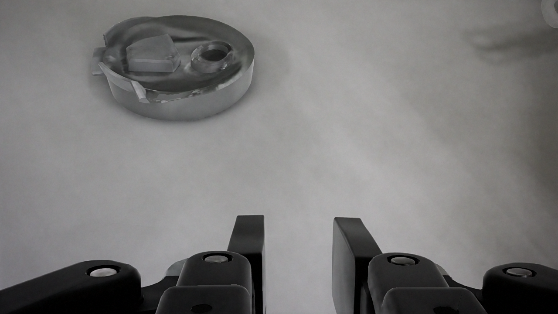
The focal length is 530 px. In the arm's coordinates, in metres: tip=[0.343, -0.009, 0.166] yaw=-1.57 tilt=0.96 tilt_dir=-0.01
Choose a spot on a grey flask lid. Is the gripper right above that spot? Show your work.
Grey flask lid: pixel (174, 82)
Going straight down, the gripper lands: below the image
Error right in the image ≈ -0.062 m
Error up in the image ≈ 0.155 m
Image right, in the arm's axes = (cos(yaw), sin(yaw)) = (cos(-1.57), sin(-1.57)) = (0.001, -1.000)
Image up, in the arm's axes = (-sin(yaw), cos(yaw)) = (1.000, 0.001)
Move = error right × image right + error up × image up = -0.062 × (0.001, -1.000) + 0.155 × (1.000, 0.001) = (0.155, 0.062) m
Goal = tip + move = (0.343, -0.009) + (0.155, 0.062) = (0.498, 0.053) m
Length of the move = √(0.155² + 0.062²) = 0.167 m
Lined up (within 0.02 m)? 0.167 ≥ 0.02, so no
